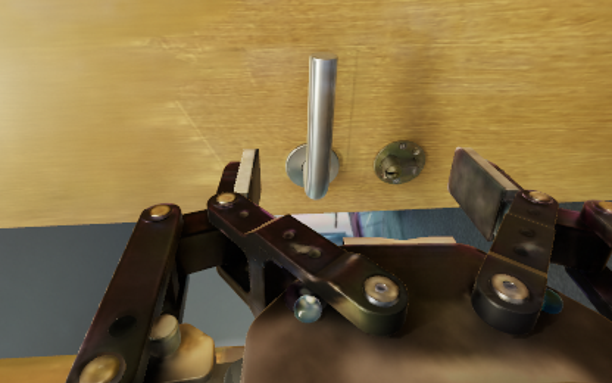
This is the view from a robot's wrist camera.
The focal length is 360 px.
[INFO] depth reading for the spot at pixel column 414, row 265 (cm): 9.0
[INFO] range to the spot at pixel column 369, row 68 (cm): 28.0
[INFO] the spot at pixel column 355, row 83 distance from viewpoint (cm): 28.7
